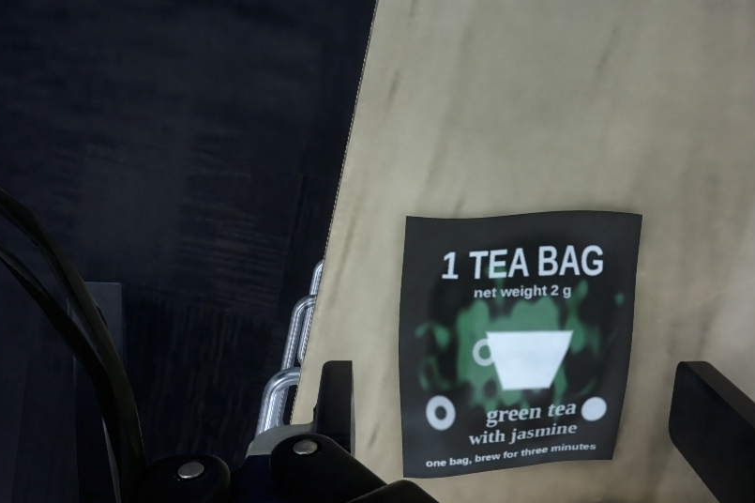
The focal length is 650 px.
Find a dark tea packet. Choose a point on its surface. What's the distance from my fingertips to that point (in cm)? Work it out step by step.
Where the fingertips would meet: pixel (506, 378), depth ≈ 16.8 cm
Dark tea packet: pixel (528, 355), depth ≈ 17.6 cm
Forward = object depth - fingertip depth = 17.6 - 16.8 = 0.8 cm
Right of the fingertips ≈ 0.8 cm
Down from the fingertips ≈ -0.5 cm
Total distance = √(forward² + right² + down²) = √(0.8² + 0.8² + (-0.5)²) = 1.2 cm
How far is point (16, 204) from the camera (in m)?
0.095
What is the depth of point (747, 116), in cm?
16.9
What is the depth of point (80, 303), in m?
0.099
